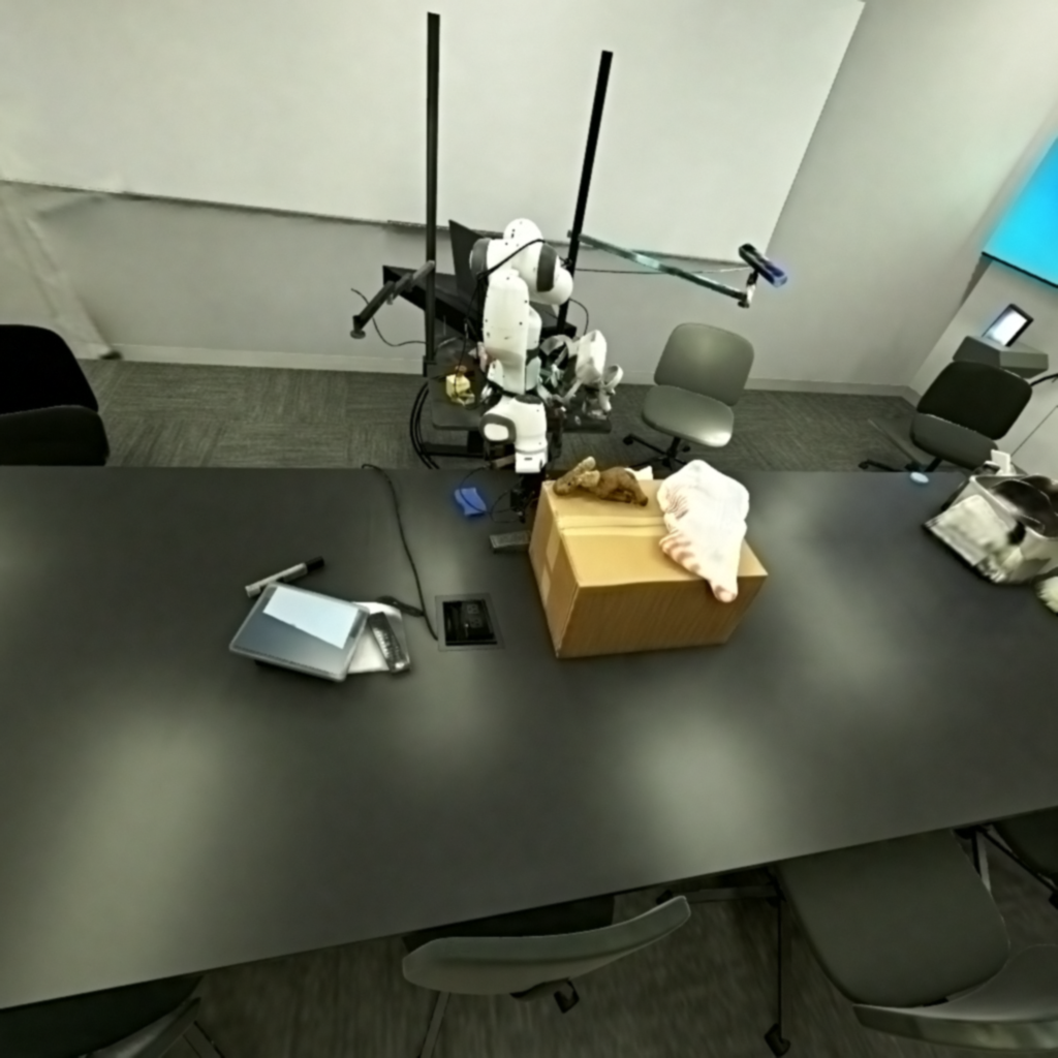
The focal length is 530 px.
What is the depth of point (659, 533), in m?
1.260
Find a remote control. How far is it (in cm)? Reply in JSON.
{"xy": [396, 654], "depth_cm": 119.9}
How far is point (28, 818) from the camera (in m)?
0.894
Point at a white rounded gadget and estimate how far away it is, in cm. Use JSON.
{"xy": [586, 372], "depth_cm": 168.2}
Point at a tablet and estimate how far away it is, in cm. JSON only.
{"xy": [311, 626], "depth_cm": 116.9}
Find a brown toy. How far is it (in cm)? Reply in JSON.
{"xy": [584, 481], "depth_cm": 126.4}
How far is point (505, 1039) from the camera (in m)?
1.299
